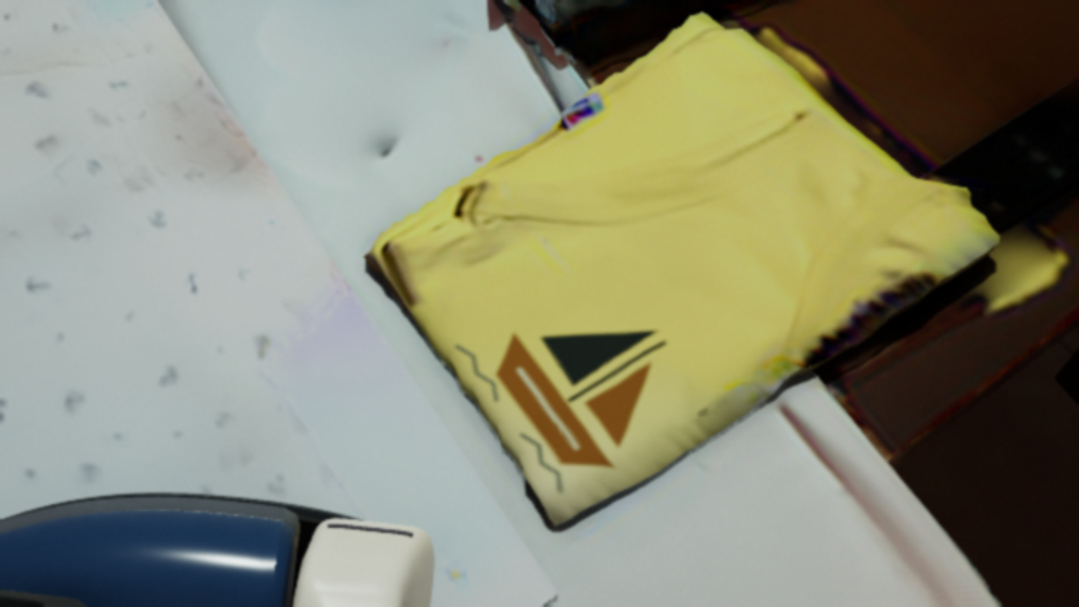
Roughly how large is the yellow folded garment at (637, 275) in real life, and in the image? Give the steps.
Physical span ≈ 20.4 cm
Edge pixels: (468, 394), (851, 126)
Span in pixels = √((851 − 468)² + (394 − 126)²) = 467 px
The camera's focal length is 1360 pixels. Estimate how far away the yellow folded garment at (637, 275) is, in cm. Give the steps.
Depth = focal length × physical span / span in pixels = 1360 × 20.4 / 467 = 59.4 cm
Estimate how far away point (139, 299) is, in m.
0.58
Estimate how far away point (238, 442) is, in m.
0.55
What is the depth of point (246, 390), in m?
0.56
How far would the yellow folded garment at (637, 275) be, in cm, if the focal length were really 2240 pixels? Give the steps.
Depth = focal length × physical span / span in pixels = 2240 × 20.4 / 467 = 97.9 cm
